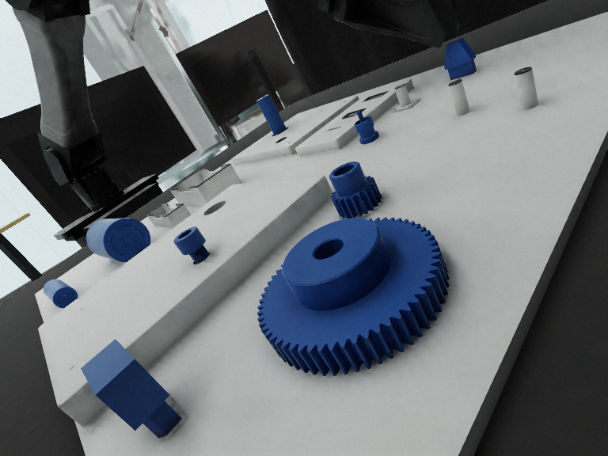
Input: Please tell me the depth of the monitor near (x=241, y=81) as seen from the camera. Report lengths in m.
Output: It's 1.711 m away.
Input: Please tell me the depth of the blue block near (x=464, y=66) as seen from the camera. Report lengths in m.
Output: It's 0.277 m away.
Input: Please tell me the depth of the large blue gear near (x=390, y=290) as seen from the camera. Report lengths in m.
Output: It's 0.099 m away.
